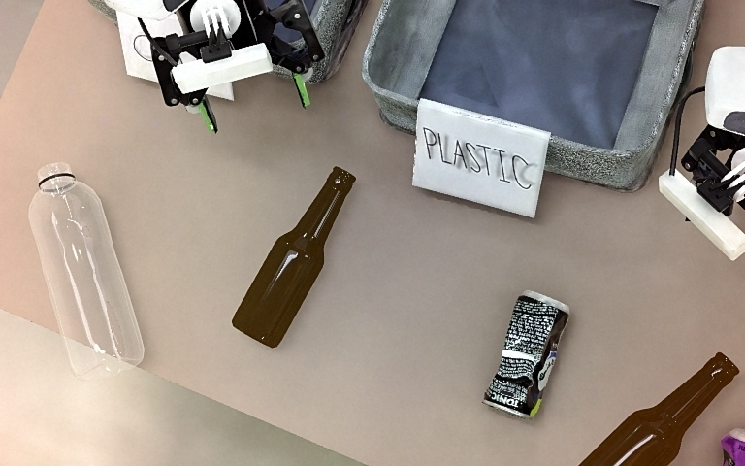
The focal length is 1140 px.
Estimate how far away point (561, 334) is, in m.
1.067
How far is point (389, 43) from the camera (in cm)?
112.0
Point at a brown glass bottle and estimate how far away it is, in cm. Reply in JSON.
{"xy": [644, 441], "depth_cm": 99.4}
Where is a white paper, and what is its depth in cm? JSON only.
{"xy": [478, 173], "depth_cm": 108.0}
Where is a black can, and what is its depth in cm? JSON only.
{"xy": [519, 354], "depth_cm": 105.1}
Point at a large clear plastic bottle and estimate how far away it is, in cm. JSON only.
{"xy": [115, 339], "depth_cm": 112.7}
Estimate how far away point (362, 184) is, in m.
1.167
